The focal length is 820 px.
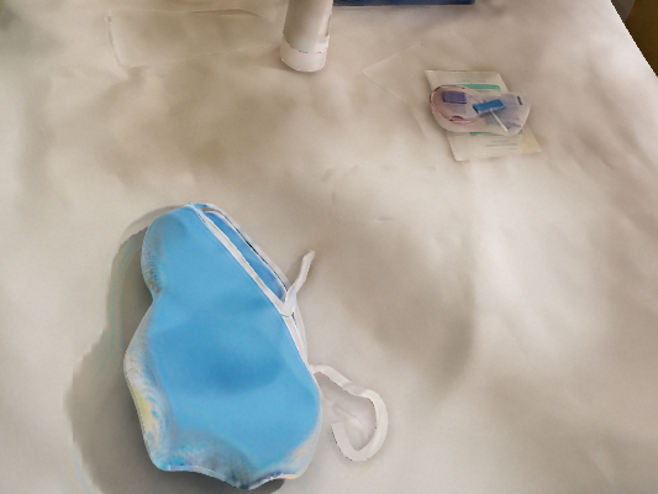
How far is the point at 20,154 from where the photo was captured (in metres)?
0.630

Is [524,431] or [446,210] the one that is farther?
[446,210]

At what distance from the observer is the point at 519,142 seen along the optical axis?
707 millimetres

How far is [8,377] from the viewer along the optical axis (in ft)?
1.671

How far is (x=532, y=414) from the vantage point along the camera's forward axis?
1.758ft

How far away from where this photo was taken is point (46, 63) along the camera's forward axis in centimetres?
70.2

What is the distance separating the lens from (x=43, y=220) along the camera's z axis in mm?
592

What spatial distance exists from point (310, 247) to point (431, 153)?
0.152 metres

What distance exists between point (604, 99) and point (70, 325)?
1.710ft

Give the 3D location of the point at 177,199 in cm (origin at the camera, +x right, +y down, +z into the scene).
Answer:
(-11.3, -3.6, 62.0)

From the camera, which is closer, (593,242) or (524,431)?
(524,431)

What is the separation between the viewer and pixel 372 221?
0.630 meters

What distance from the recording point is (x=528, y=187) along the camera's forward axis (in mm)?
677

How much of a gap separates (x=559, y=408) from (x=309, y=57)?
370mm

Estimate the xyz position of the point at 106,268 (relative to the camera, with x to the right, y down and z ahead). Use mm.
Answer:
(-152, 15, 571)

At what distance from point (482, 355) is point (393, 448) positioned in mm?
98

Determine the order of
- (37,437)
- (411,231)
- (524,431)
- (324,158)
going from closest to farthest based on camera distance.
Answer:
(37,437)
(524,431)
(411,231)
(324,158)
